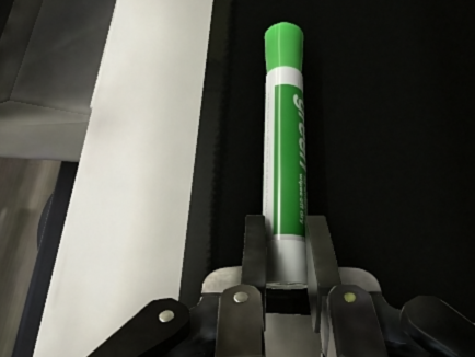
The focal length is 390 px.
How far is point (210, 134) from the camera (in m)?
0.184
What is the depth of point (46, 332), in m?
0.151
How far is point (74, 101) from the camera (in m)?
0.223
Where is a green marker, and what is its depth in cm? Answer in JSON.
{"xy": [292, 262], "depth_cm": 13.7}
